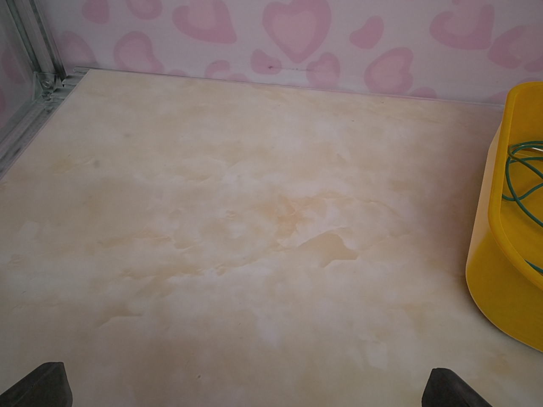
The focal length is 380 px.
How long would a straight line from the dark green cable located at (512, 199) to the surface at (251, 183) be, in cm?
approx. 21 centimetres

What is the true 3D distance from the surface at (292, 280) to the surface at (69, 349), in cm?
approx. 14 centimetres

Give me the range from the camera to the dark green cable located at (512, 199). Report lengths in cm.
approx. 31 centimetres

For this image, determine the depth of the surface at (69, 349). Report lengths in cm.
approx. 22 centimetres

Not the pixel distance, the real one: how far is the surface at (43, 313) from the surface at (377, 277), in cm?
approx. 22 centimetres

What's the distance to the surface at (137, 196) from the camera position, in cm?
approx. 30 centimetres

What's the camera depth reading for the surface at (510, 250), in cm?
approx. 20 centimetres

